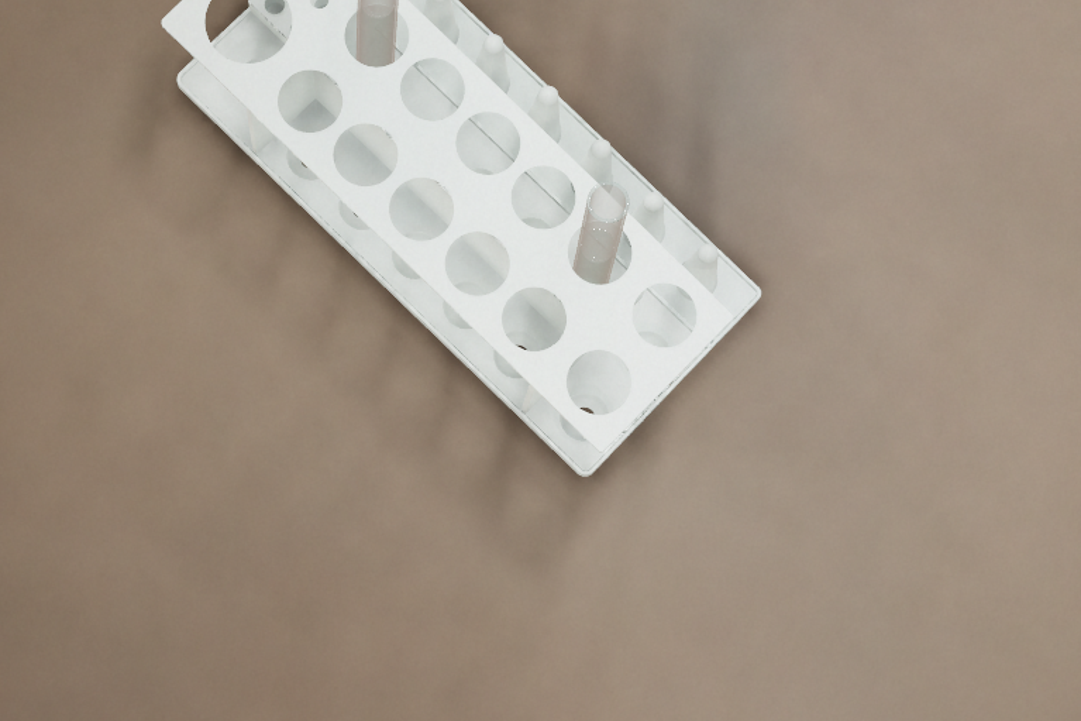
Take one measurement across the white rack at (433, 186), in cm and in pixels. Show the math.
Actual size ≈ 10.2 cm
Opposite edges: (360, 263), (539, 78)
Size in the image = √((539 − 360)² + (263 − 78)²) = 257 px
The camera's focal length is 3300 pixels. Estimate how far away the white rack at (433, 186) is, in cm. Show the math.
Depth = focal length × actual size ÷ size in the image = 3300 × 10.2 ÷ 257 = 131.0 cm
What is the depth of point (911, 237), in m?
1.31
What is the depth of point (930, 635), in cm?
128.1
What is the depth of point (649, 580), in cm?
127.4
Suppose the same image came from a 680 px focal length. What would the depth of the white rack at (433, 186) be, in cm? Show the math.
Depth = focal length × actual size ÷ size in the image = 680 × 10.2 ÷ 257 = 27.0 cm
